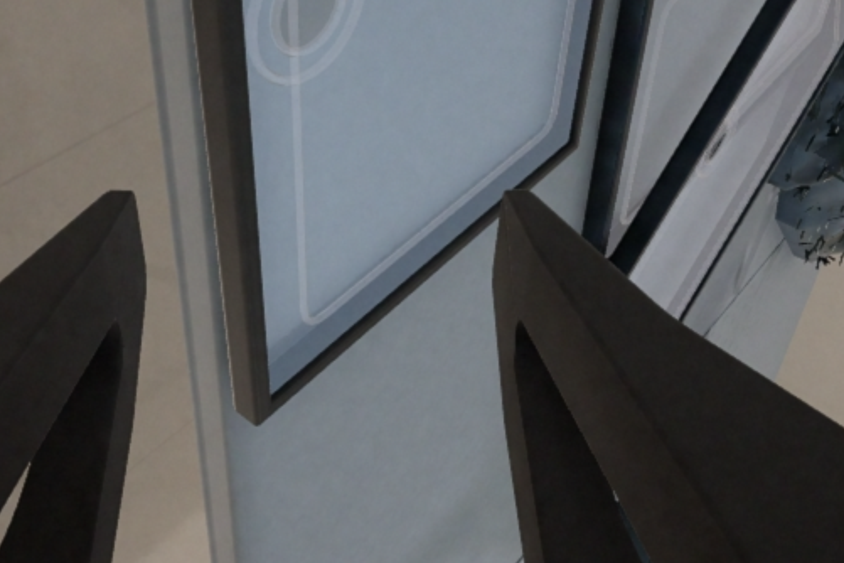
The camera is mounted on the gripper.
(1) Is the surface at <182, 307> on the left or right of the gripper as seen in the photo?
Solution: left
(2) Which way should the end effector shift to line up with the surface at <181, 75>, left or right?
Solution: left
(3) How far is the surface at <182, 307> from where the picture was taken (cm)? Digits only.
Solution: 29.9
